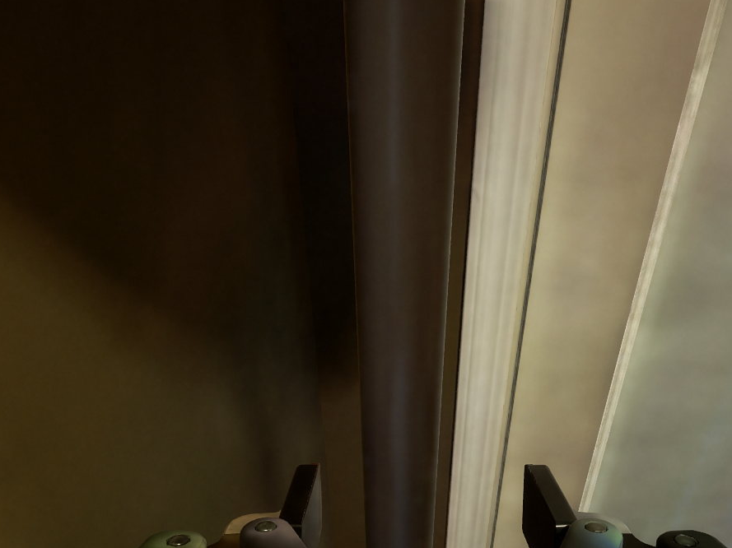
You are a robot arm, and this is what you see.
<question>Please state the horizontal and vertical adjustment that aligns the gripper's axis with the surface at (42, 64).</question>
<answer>left by 0.185 m / up by 0.149 m</answer>
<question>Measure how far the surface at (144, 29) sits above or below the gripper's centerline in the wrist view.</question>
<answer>up by 0.184 m</answer>
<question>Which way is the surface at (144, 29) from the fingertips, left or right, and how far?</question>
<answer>left by 0.160 m</answer>
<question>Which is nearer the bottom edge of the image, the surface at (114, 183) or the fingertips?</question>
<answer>the fingertips</answer>
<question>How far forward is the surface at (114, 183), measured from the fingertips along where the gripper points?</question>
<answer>roughly 0.232 m</answer>
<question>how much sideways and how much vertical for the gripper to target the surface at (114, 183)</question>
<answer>left by 0.177 m / up by 0.091 m</answer>
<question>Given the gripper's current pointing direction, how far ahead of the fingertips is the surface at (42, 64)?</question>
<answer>roughly 0.171 m</answer>
